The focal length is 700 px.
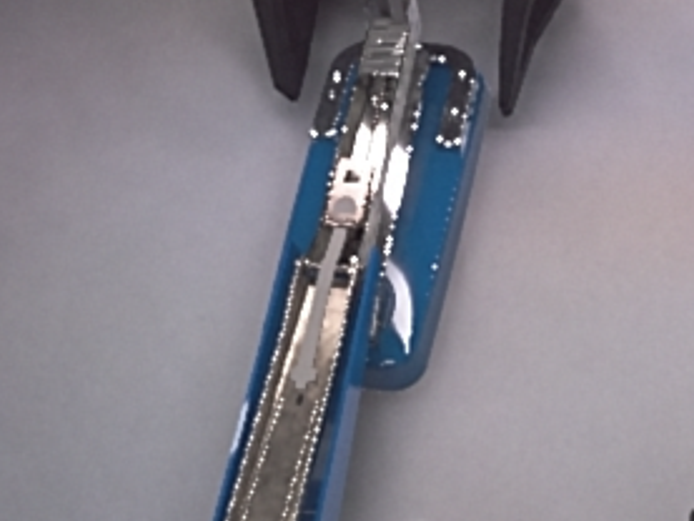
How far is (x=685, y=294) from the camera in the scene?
8.21 inches

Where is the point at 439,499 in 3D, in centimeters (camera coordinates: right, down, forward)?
(2.7, 6.9, 19.6)

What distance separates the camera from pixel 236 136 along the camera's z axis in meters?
0.295

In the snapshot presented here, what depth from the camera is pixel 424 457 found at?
0.204 meters

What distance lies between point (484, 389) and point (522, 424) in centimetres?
1.7

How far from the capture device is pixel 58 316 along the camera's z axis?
26.8cm

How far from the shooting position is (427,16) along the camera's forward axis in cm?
30.9

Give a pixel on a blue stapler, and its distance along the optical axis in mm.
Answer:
(324,321), 209 mm

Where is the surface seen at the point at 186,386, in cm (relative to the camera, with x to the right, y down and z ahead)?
(-4.6, 4.1, 24.0)

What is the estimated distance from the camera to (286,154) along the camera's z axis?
0.284 metres

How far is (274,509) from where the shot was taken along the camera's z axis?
0.181 metres

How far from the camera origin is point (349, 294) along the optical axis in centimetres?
20.4
